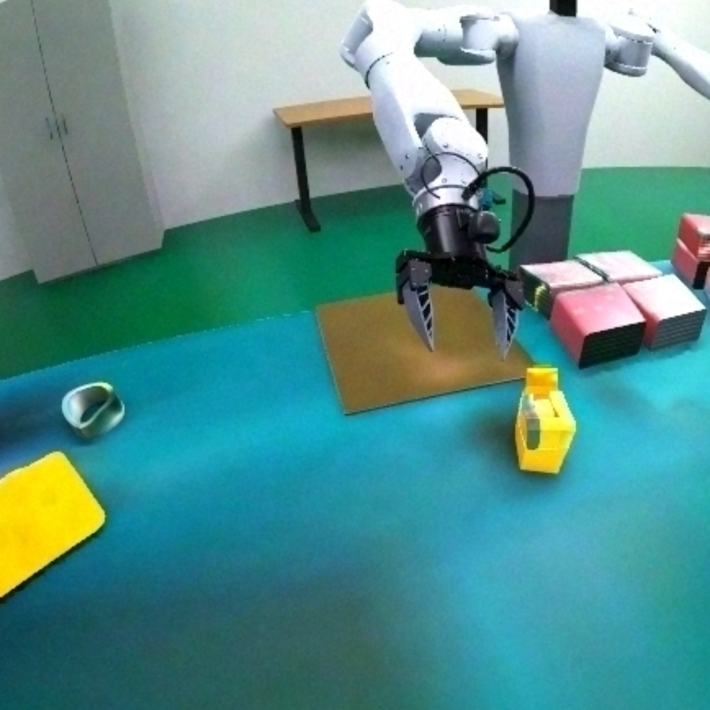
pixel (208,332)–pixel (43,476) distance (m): 0.444
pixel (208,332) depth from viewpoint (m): 1.063
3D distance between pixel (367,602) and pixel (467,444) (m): 0.280
